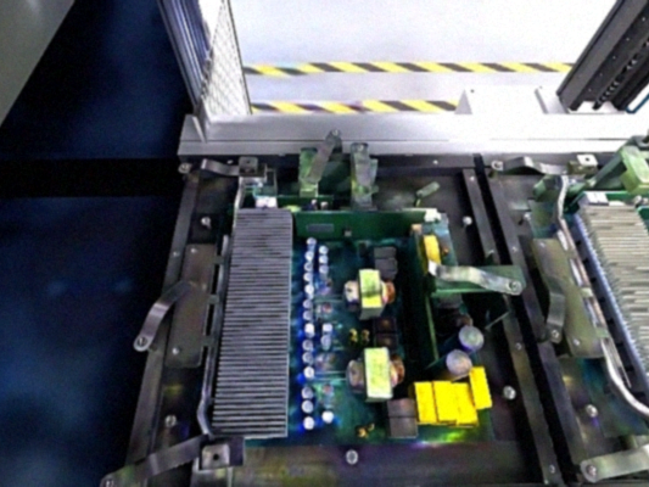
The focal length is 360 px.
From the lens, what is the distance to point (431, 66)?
167.8 centimetres

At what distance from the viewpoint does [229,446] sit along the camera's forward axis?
0.216 m

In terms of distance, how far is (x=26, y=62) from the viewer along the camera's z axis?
14.2 centimetres

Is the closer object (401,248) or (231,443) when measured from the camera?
(231,443)

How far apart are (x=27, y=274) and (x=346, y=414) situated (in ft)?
1.533

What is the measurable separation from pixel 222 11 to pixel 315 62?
4.440 feet

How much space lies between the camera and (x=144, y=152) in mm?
584

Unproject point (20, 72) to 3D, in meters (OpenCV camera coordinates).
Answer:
(-0.117, -0.065, 0.139)

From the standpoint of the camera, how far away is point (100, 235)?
0.509 meters

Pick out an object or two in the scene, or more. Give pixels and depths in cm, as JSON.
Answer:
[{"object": "circuit board", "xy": [359, 332], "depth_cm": 30.1}]

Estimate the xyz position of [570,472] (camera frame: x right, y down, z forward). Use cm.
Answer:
(16.9, 15.8, 24.8)

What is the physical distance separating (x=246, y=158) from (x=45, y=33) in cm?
17.6

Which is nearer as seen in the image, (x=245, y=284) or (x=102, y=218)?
(x=245, y=284)

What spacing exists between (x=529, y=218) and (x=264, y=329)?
265 millimetres

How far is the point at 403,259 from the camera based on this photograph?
13.19 inches

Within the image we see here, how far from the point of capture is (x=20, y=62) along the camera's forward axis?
13.9 centimetres

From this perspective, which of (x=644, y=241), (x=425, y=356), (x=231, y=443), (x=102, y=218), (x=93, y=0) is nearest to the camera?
(x=231, y=443)

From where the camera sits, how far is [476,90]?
3.308ft
